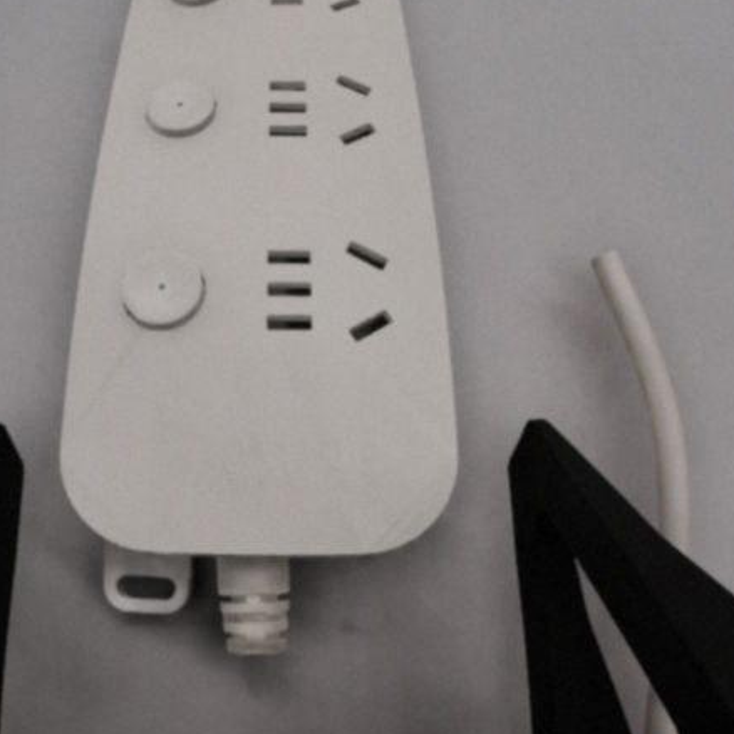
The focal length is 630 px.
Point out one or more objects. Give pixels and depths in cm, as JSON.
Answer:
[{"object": "white power strip", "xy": [258, 205], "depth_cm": 11.4}]

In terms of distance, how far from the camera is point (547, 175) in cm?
16.4

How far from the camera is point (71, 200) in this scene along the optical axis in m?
0.143

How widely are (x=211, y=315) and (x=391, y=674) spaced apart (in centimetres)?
8.1

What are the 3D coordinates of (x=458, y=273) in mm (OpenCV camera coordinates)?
(22, -22, 151)

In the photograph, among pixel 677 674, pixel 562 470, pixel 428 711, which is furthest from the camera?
pixel 428 711

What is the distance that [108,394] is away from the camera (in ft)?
0.327

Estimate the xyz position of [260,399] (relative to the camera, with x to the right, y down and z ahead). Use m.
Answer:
(-0.018, 0.005, 0.103)

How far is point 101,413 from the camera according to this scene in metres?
0.099

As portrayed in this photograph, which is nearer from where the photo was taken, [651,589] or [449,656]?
[651,589]

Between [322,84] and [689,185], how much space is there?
119 mm

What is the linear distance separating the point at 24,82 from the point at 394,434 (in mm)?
149

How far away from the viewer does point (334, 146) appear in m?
0.121

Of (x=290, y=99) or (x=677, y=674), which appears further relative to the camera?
(x=290, y=99)

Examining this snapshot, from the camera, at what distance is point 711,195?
172 mm

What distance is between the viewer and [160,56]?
0.123 metres

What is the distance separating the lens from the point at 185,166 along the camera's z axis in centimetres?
11.5

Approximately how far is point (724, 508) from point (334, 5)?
0.158 meters
